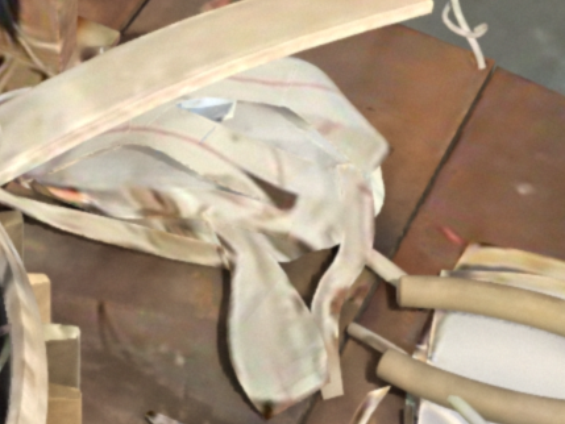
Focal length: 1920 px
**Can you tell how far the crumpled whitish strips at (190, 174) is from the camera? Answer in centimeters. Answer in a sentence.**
The scene depth at the crumpled whitish strips at (190, 174) is 76.0 centimeters.

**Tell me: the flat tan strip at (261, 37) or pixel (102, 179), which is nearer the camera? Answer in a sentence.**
In the depth comparison of the flat tan strip at (261, 37) and pixel (102, 179), the closer one is the flat tan strip at (261, 37).

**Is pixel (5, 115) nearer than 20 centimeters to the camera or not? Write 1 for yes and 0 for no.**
0

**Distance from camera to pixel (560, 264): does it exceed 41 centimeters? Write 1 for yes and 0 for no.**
1

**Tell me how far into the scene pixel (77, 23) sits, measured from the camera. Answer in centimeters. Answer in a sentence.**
Pixel (77, 23) lies at roughly 81.6 centimeters from the camera.

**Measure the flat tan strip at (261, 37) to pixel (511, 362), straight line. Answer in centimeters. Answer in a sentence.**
The flat tan strip at (261, 37) and pixel (511, 362) sit about 34.4 centimeters from each other.

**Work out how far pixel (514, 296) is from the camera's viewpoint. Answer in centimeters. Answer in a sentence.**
The image puts pixel (514, 296) at a depth of 72.7 centimeters.

